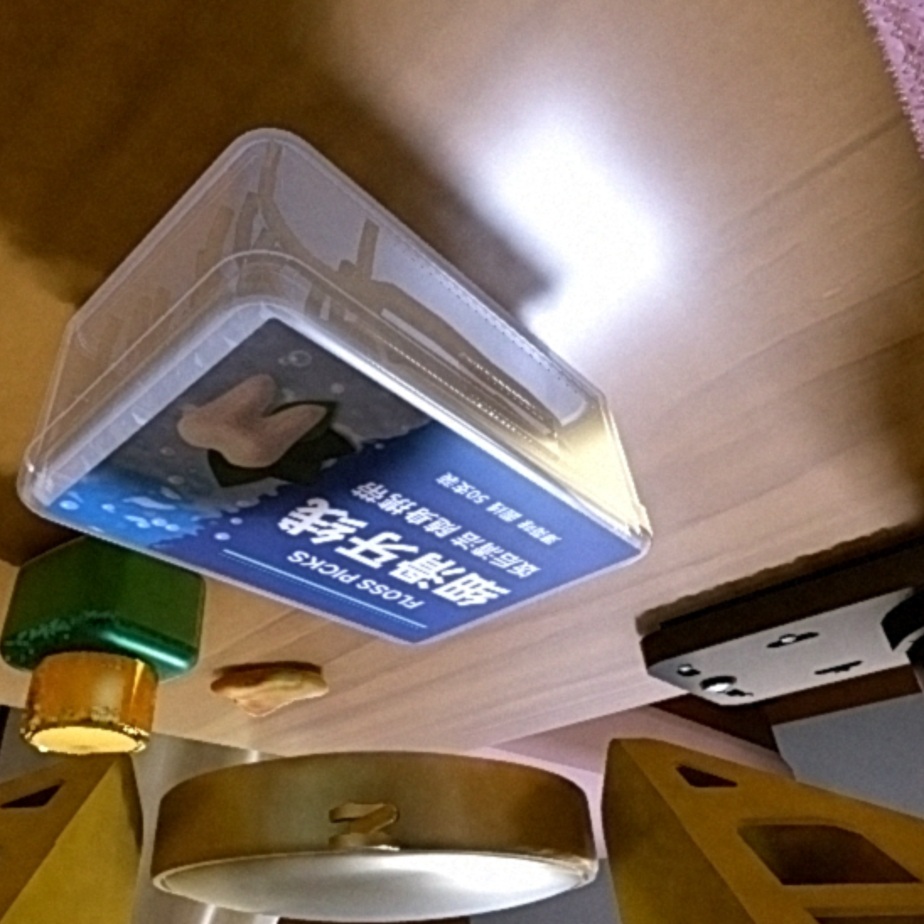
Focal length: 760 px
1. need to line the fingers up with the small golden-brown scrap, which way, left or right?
In the photo, the small golden-brown scrap is found to the left of the gripper.
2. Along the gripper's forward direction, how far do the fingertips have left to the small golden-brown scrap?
For the fingertips to be even with the small golden-brown scrap, the arm must advance 0.146 meters.
